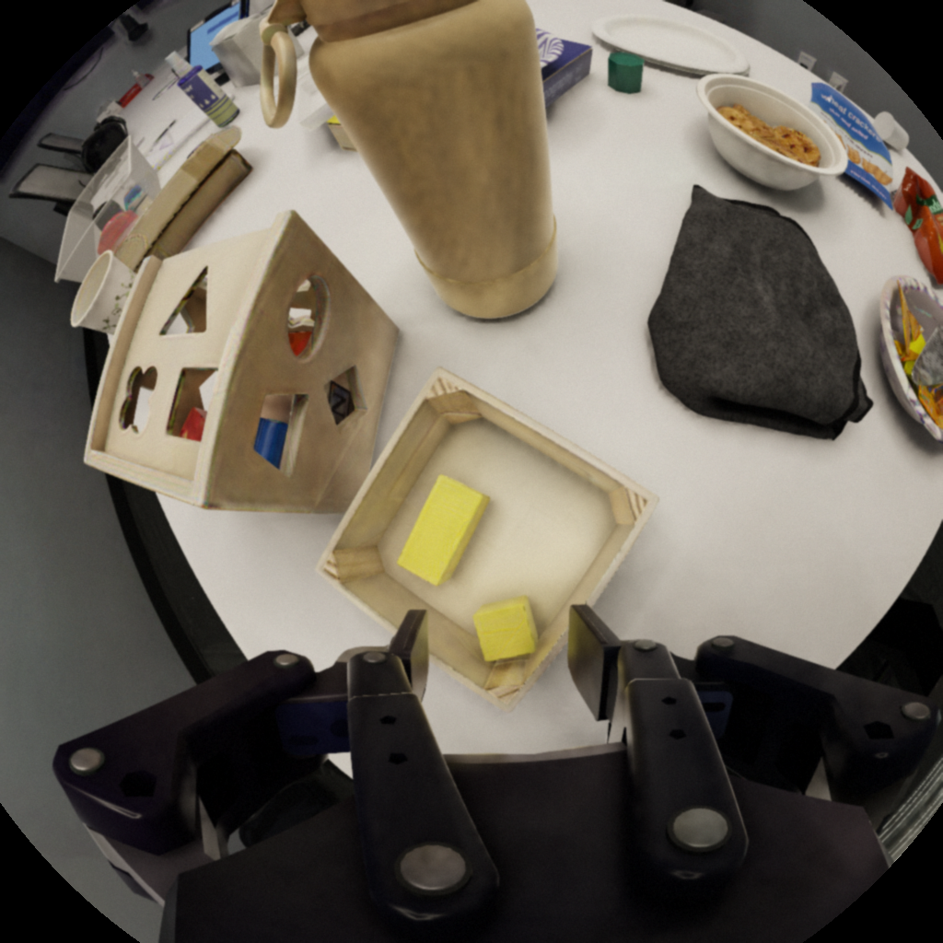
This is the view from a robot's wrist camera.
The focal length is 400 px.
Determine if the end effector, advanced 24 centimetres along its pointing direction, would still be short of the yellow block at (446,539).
Nope.
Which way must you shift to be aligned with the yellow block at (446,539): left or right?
left
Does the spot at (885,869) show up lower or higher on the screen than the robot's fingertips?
Lower.
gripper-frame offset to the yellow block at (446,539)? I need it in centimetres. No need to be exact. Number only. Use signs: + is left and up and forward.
2, 2, 10
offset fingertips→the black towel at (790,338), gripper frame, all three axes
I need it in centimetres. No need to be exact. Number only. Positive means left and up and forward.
-18, 13, 5
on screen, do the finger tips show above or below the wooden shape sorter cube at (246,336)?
Below.
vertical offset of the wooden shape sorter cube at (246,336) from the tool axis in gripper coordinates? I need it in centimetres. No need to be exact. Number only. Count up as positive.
11
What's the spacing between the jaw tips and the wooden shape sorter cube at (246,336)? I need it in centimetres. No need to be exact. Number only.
15
